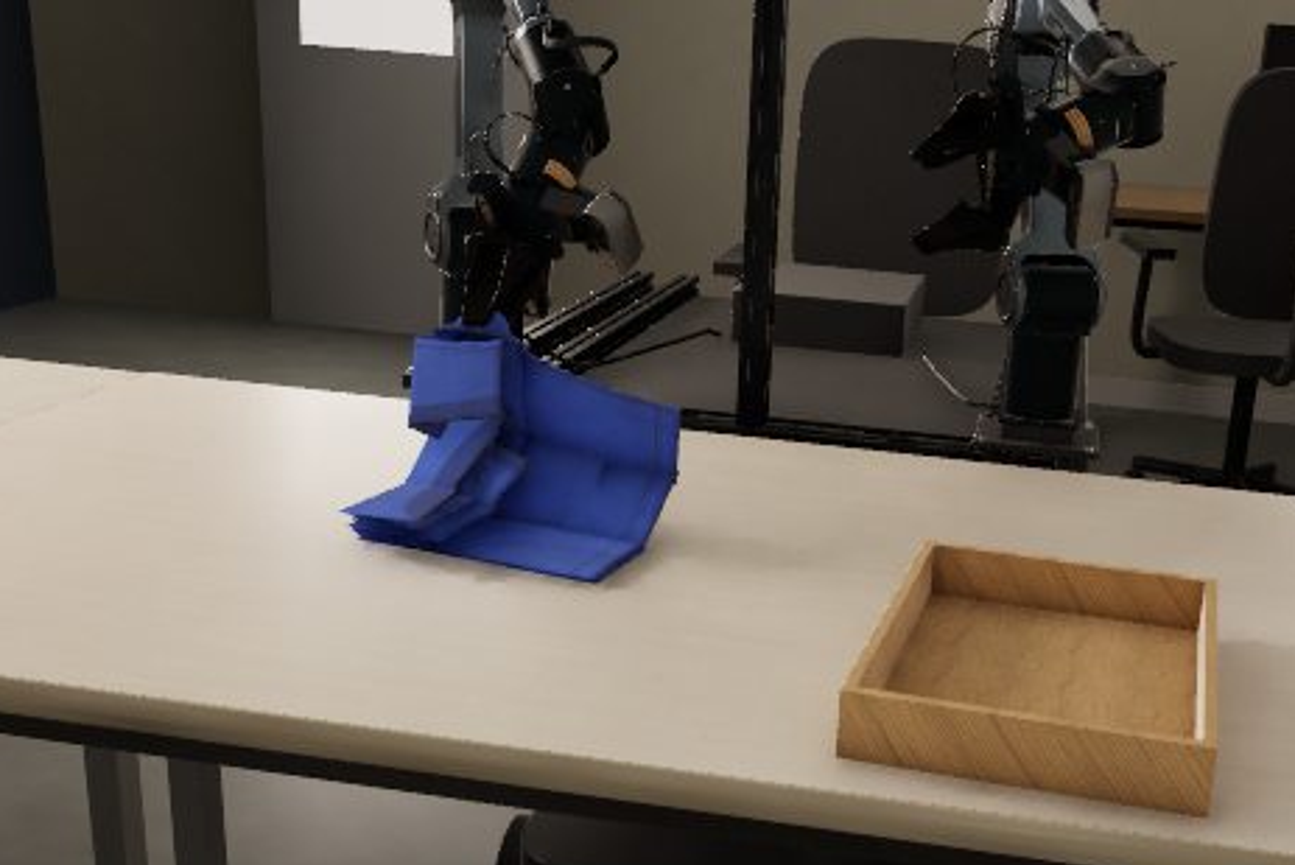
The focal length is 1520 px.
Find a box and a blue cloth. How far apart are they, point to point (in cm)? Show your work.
Box: at (1114, 678), depth ≈ 100.4 cm
Blue cloth: at (516, 499), depth ≈ 121.8 cm
Offset across the image ≈ 46.1 cm
Depth offset = 121.8 - 100.4 = 21.4 cm
Total distance = √(offset across the image² + depth offset²) = √(46.1² + 21.4²) = 50.8 cm
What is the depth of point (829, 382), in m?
1.830
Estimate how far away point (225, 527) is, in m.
1.175
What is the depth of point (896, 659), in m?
1.009
